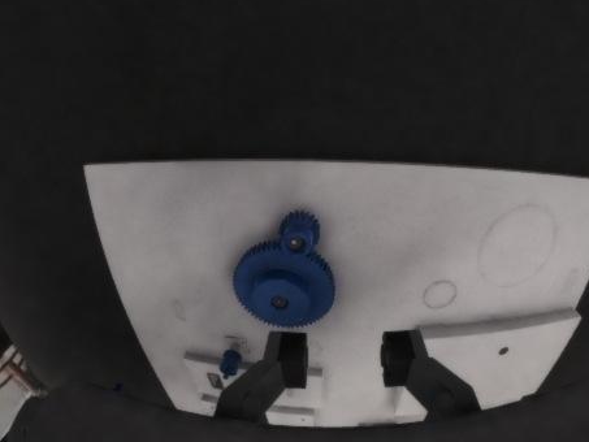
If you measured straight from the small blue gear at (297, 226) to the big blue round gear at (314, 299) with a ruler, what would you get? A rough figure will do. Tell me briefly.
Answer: Roughly 5cm.
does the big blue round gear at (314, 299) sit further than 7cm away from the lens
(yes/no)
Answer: yes
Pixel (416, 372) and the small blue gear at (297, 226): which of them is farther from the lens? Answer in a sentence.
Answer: That's the small blue gear at (297, 226).
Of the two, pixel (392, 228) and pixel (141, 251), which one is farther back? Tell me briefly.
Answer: Pixel (141, 251), by depth.
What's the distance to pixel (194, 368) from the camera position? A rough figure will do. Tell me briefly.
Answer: About 23cm from the camera.
